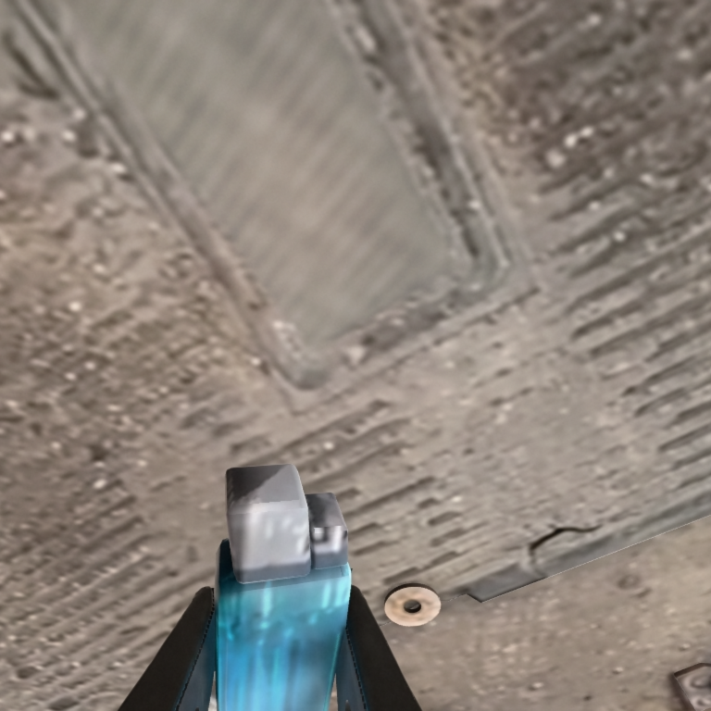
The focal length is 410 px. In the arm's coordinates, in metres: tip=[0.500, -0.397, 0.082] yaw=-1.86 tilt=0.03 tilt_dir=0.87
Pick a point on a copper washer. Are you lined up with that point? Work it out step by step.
Copper washer: pixel (399, 612)
Going straight down, the gripper lands at: (288, 500)
Offset right in the picture ≈ 0.039 m
Offset up in the picture ≈ -0.042 m
Picture right, in the arm's axes = (cos(yaw), sin(yaw)) = (cos(-1.86), sin(-1.86)) = (-0.285, -0.958)
Picture up, in the arm's axes = (-sin(yaw), cos(yaw)) = (0.958, -0.285)
Move = offset right * picture right + offset up * picture up = 0.039 * (-0.285, -0.958) + (-0.042) * (0.958, -0.285) = (-0.051, -0.025) m
Target = tip + move = (0.500, -0.397) + (-0.051, -0.025) = (0.449, -0.422) m
Length of the move = sqrt((-0.051)^2 + (-0.025)^2) = 0.057 m
Lined up (within 0.02 m)? 0.057 >= 0.02, so no
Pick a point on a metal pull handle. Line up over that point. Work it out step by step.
Metal pull handle: pixel (707, 682)
Going straight down, the gripper lands at: (288, 500)
Offset right in the picture ≈ 0.158 m
Offset up in the picture ≈ -0.073 m
Picture right, in the arm's axes = (cos(yaw), sin(yaw)) = (cos(-1.86), sin(-1.86)) = (-0.285, -0.958)
Picture up, in the arm's axes = (-sin(yaw), cos(yaw)) = (0.958, -0.285)
Move = offset right * picture right + offset up * picture up = 0.158 * (-0.285, -0.958) + (-0.073) * (0.958, -0.285) = (-0.115, -0.131) m
Target = tip + move = (0.500, -0.397) + (-0.115, -0.131) = (0.385, -0.528) m
Length of the move = sqrt((-0.115)^2 + (-0.131)^2) = 0.174 m
Already lined up (within 0.02 m)? 0.174 >= 0.02, so no
